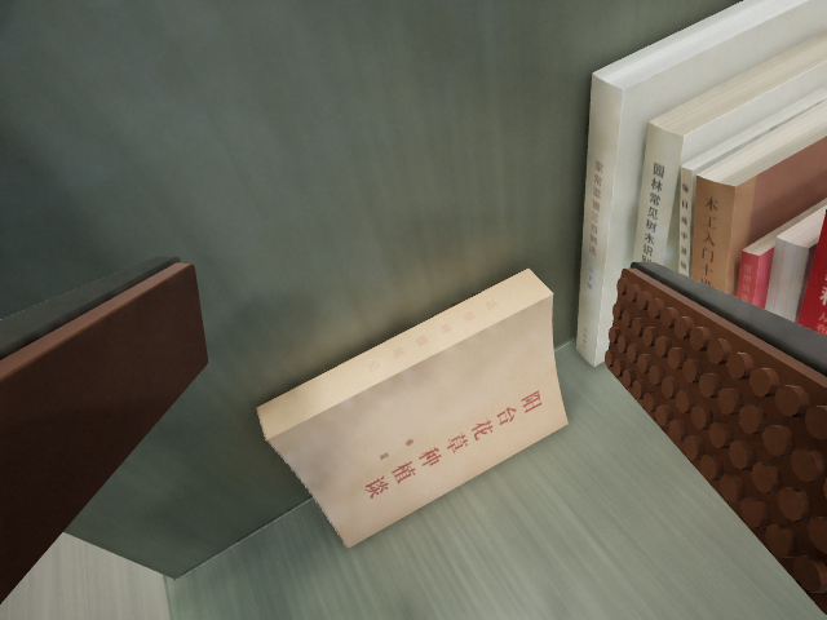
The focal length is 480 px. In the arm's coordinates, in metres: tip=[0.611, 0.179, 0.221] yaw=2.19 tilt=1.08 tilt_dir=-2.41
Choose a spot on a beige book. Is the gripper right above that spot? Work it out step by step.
Beige book: at (355, 456)
Where the gripper would land: (492, 593)
Error right in the picture ≈ -0.084 m
Error up in the picture ≈ 0.075 m
Picture right, in the arm's axes = (cos(yaw), sin(yaw)) = (cos(2.19), sin(2.19)) = (-0.580, 0.814)
Picture up, in the arm's axes = (-sin(yaw), cos(yaw)) = (-0.814, -0.580)
Move = error right × picture right + error up × picture up = -0.084 × (-0.580, 0.814) + 0.075 × (-0.814, -0.580) = (-0.012, -0.112) m
New position = tip + move = (0.611, 0.179) + (-0.012, -0.112) = (0.599, 0.067) m
Distance to move = √((-0.012)² + (-0.112)²) = 0.113 m
Lined up (within 0.02 m)? 0.113 ≥ 0.02, so no
